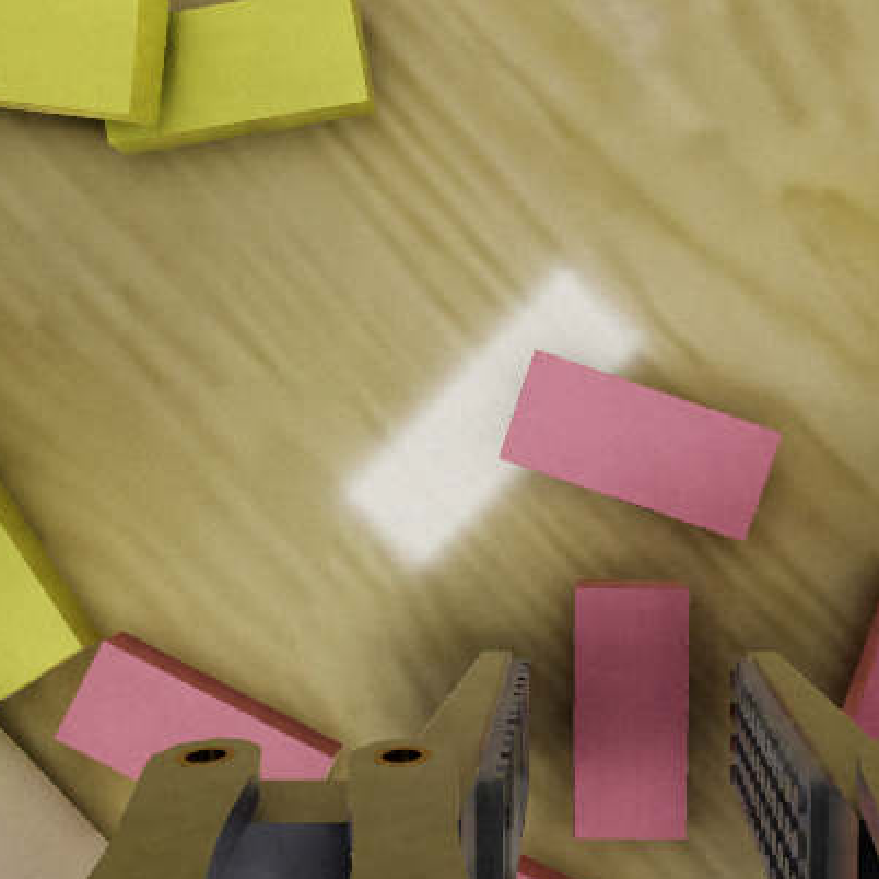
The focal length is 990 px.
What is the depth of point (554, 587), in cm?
18.1
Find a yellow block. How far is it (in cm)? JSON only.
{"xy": [324, 77], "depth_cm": 16.8}
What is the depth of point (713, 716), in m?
0.18
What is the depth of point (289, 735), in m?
0.17
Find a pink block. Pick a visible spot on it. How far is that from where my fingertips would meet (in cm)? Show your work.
Where the fingertips would meet: at (629, 725), depth ≈ 16.2 cm
Pink block: at (648, 744), depth ≈ 17.5 cm
Ahead = object depth - fingertip depth = 17.5 - 16.2 = 1.3 cm
Right of the fingertips ≈ 0.4 cm
Down from the fingertips ≈ 0.7 cm
Distance = √(ahead² + right² + down²) = √(1.3² + 0.4² + 0.7²) = 1.5 cm
